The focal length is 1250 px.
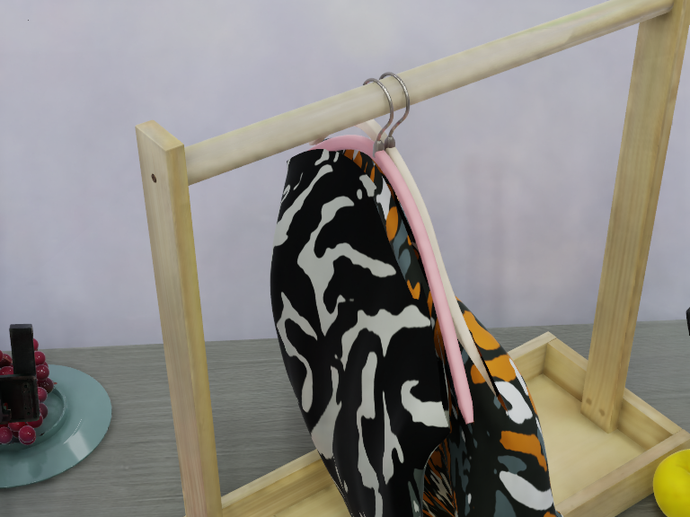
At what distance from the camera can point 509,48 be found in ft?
3.42

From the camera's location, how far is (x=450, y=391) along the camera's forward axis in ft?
3.17

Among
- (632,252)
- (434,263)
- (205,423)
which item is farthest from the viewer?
(632,252)

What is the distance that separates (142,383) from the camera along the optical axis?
156.9 cm

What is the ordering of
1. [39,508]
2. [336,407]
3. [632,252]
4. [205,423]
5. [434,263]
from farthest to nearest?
[39,508]
[632,252]
[336,407]
[205,423]
[434,263]

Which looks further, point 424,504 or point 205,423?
point 424,504

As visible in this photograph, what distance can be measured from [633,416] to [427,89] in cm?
59.2

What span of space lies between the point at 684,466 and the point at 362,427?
450 mm

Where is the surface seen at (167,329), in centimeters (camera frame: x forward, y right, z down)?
(100.5, -14.3, 5.8)

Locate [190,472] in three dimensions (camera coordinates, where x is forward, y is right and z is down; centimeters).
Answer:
(109.1, -13.5, 18.7)

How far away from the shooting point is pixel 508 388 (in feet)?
3.06

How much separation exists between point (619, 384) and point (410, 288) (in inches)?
19.96

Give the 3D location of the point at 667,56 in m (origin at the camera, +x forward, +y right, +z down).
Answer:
(1.162, 0.300, -0.188)

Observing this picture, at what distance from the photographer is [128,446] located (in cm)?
147.6

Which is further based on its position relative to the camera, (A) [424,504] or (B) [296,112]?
(A) [424,504]

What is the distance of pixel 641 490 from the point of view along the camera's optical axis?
1.36 m

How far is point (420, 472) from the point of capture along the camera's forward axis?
0.95 metres

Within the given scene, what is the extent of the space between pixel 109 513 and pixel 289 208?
42.8 centimetres

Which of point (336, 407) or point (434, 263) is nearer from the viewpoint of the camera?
point (434, 263)

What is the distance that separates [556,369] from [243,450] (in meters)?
0.39

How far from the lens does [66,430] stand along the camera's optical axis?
1486 mm

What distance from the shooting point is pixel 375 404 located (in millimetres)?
1018

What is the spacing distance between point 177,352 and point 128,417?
1.777 ft
